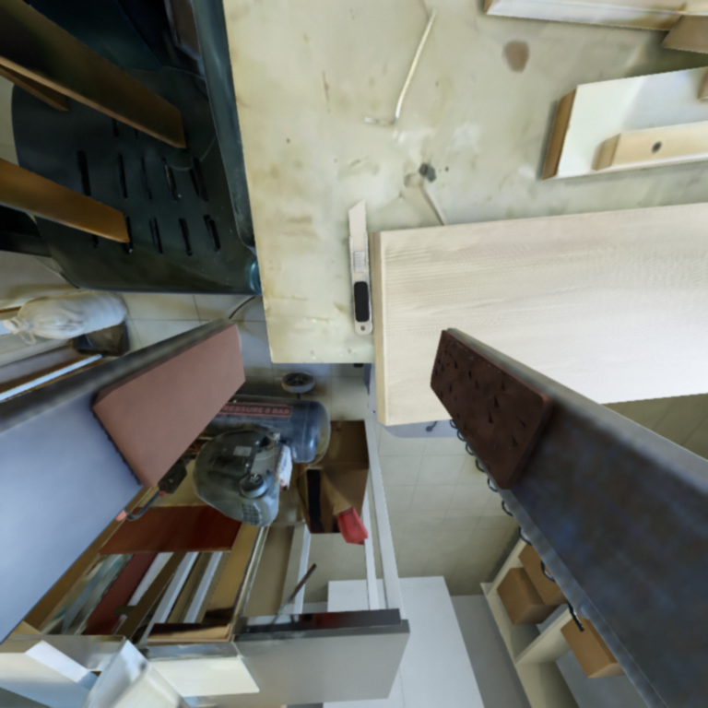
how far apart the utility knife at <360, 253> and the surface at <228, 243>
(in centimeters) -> 32.8 cm.
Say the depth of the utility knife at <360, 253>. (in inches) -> 9.9 in.
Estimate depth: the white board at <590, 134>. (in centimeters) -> 21.0 cm.
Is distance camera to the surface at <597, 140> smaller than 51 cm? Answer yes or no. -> Yes.
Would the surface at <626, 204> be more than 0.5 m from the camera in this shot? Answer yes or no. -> No.
